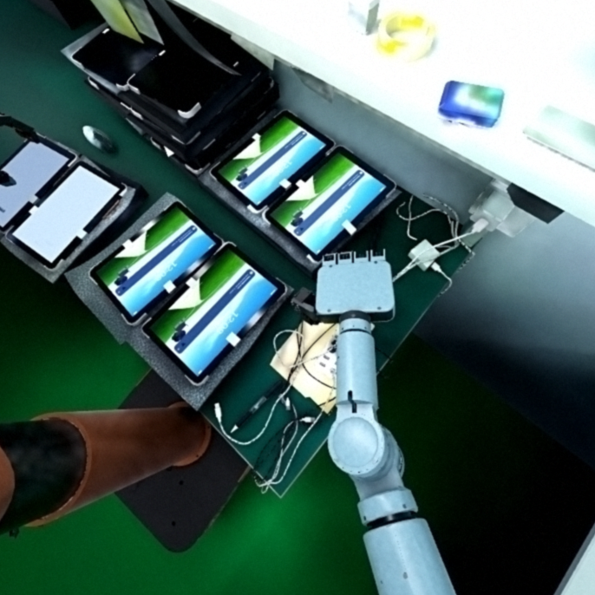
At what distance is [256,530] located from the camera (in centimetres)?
118.5

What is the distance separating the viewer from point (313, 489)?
121.8cm

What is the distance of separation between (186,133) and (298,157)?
0.244m

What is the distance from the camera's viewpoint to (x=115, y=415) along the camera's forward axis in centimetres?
61.9

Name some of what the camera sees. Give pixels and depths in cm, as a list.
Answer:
- blue box (466, 94): 26.3 cm
- black tablet (225, 279): 61.6 cm

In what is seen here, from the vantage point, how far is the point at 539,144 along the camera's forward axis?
26.3 centimetres

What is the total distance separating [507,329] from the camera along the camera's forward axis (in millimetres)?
895

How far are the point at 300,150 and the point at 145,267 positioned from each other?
1.394 ft

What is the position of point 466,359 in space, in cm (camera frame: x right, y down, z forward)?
(63.0, 23.0, 122.7)

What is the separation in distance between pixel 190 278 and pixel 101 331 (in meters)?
1.092

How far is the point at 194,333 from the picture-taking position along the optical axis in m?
0.586

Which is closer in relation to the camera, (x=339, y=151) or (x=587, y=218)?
(x=587, y=218)

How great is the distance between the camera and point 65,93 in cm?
88.1

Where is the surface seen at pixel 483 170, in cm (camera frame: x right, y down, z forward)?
(17.6, -12.1, 30.4)

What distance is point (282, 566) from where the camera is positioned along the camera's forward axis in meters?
1.151

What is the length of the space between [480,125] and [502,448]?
1347mm

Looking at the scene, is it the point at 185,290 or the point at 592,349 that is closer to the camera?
the point at 185,290

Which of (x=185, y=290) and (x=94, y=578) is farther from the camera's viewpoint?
(x=94, y=578)
